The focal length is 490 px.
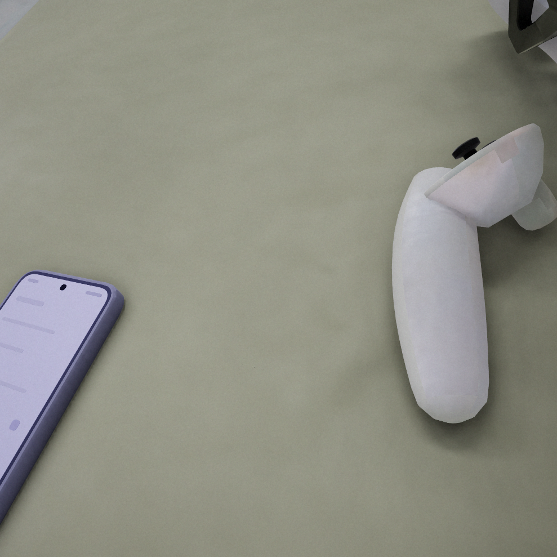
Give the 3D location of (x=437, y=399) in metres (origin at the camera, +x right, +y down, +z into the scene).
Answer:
(0.056, 0.043, 0.172)

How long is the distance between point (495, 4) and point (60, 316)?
0.962ft

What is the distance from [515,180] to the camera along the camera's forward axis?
0.617 ft

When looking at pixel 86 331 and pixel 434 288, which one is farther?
pixel 86 331

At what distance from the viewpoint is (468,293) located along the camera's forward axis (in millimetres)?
183

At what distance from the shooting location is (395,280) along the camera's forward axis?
0.658 feet

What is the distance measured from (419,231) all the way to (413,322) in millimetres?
39

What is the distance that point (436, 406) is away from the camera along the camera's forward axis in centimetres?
17.4

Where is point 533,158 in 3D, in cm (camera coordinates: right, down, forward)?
(9.9, -4.7, 18.9)

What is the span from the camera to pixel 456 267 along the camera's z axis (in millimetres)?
187

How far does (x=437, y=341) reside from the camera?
0.176m

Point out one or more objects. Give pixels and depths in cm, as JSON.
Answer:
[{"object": "white vr controller", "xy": [512, 169], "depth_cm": 18.6}]

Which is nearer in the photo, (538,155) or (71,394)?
(538,155)

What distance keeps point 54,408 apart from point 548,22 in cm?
28.3

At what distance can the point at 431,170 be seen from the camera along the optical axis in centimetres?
21.6

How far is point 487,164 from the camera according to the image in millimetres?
185

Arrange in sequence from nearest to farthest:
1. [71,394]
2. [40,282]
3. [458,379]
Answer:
[458,379] < [71,394] < [40,282]

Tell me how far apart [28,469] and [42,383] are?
0.132 ft
